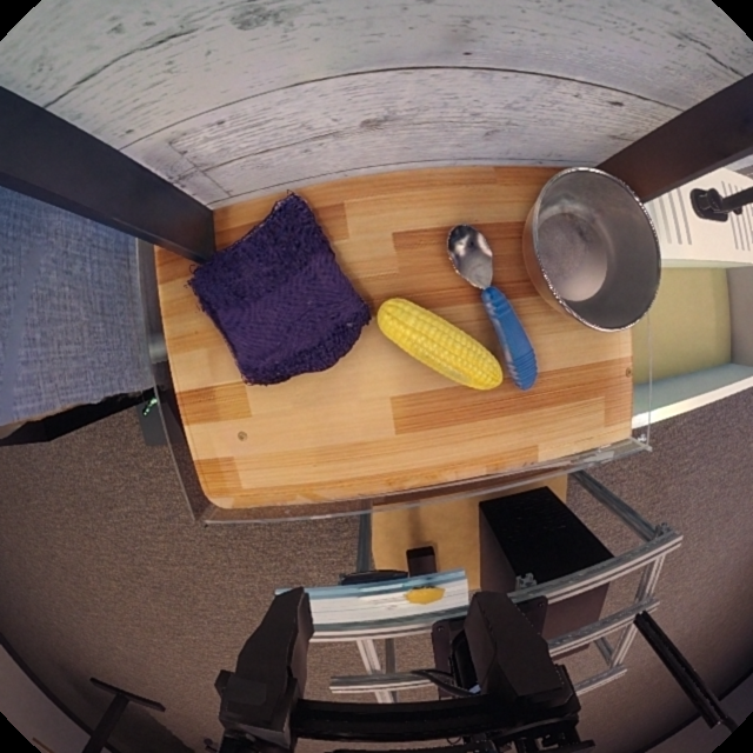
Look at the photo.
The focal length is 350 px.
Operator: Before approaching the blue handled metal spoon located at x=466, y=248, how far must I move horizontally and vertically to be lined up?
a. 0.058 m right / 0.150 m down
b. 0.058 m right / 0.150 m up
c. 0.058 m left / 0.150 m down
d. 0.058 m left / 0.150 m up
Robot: b
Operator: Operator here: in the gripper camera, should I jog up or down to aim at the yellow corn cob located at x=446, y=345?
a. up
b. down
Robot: a
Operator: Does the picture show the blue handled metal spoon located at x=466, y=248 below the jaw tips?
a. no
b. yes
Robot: a
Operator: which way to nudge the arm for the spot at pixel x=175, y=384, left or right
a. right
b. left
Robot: b
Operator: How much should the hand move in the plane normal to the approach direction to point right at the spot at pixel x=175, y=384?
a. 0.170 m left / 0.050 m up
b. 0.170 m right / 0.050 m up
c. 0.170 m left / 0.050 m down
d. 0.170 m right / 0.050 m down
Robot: a
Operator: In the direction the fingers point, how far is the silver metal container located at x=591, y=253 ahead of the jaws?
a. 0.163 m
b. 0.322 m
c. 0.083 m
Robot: a
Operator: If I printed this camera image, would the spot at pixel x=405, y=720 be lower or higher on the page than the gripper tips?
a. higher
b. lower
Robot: b
